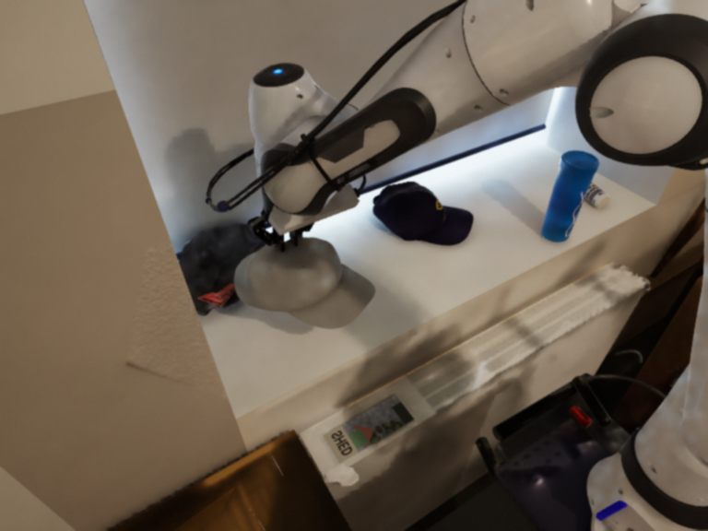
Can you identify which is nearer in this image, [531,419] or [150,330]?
[150,330]

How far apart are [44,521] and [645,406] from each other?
66.67 inches

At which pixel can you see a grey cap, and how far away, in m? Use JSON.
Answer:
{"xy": [307, 265], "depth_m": 0.879}

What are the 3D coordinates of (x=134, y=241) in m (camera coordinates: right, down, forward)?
(-0.252, -0.028, 0.546)

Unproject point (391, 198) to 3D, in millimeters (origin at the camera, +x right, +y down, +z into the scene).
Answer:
(94, -169, 1203)

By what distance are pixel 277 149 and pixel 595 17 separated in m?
0.35

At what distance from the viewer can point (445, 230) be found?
120.7 centimetres

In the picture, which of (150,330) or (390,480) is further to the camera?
(390,480)

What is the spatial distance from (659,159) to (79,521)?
954 mm

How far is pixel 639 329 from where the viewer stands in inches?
78.63

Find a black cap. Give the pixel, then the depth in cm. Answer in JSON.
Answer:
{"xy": [408, 206], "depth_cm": 117.6}

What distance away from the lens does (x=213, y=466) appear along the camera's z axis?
905 millimetres

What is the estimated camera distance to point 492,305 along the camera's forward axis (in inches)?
44.60

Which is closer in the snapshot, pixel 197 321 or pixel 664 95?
pixel 664 95

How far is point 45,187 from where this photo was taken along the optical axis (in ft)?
1.52

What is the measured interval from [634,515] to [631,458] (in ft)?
0.26

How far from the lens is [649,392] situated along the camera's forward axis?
156.5cm

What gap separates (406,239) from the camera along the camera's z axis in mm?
1200

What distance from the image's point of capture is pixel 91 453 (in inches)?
28.04
